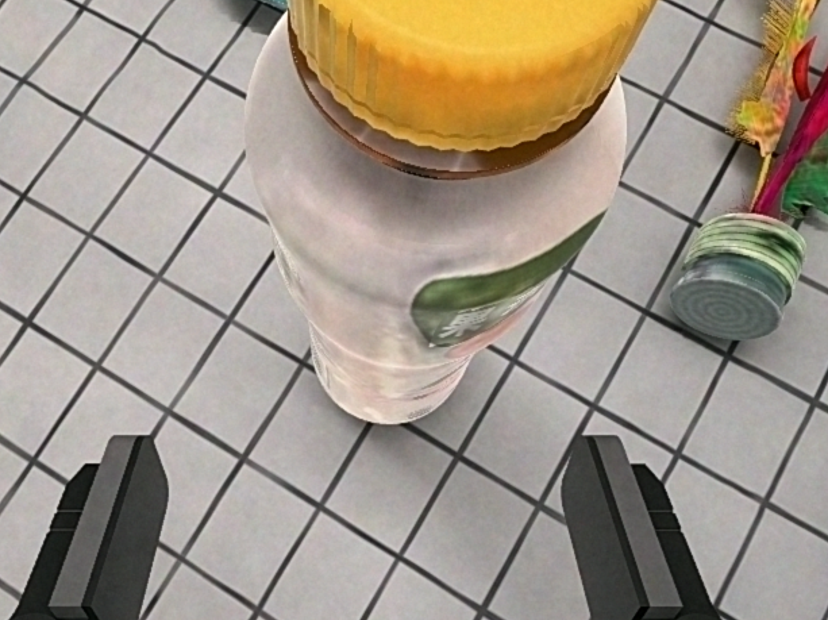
[request] How much more must the gripper move forward for its fingers to be level with the colourful feather shuttlecock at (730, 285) (inches)? A rough figure will do.
[reply] 4 inches.
[request] How far ahead of the fingertips is the spot at (518, 324), measured along the gripper's pointing direction (inches)? A rough figure will do.
[reply] 5 inches.
[request] Sideways adjustment for the colourful feather shuttlecock (inches)? A rough figure will do.
[reply] Right: 5 inches.
[request] What is the separation between the fingertips and the spot at (746, 359) (inches)? A rough figure will do.
[reply] 8 inches.
[request] Left or right of the gripper: the spot at (518, 324)?
[reply] Right.
